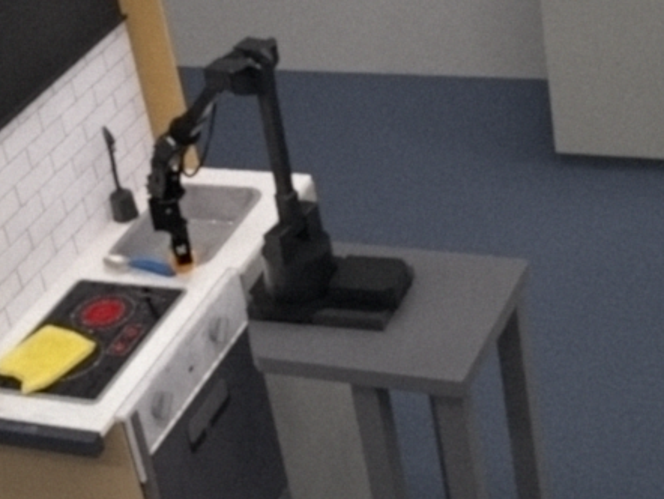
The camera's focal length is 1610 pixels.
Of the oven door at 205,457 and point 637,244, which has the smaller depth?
oven door at 205,457
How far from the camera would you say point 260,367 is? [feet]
7
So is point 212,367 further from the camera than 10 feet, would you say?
nope
